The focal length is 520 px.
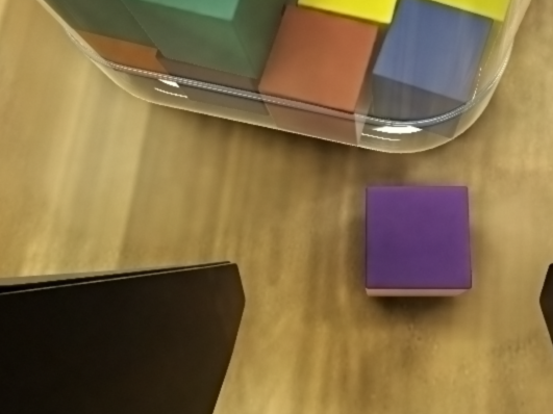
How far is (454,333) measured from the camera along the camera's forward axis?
0.137m

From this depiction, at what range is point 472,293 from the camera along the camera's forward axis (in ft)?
0.456

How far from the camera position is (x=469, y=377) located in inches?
5.27

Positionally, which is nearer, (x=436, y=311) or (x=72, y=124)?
(x=436, y=311)

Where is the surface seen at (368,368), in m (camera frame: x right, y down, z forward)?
(0.026, 0.045, 0.140)

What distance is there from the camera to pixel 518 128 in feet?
0.484

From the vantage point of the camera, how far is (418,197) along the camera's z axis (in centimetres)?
12.3

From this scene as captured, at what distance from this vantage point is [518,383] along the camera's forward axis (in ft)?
0.429

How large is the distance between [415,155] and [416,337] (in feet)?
0.176

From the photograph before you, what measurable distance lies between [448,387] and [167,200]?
98 mm

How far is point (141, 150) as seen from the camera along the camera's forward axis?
16.9 cm

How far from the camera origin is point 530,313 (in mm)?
134

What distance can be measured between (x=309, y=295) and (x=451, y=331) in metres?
0.041

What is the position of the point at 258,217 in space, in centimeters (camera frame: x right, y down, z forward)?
(-0.4, 0.3, 15.6)

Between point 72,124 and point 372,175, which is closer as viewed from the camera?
point 372,175

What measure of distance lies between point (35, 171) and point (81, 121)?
0.020 metres

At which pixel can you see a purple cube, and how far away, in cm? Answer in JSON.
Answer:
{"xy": [402, 230], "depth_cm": 12.1}
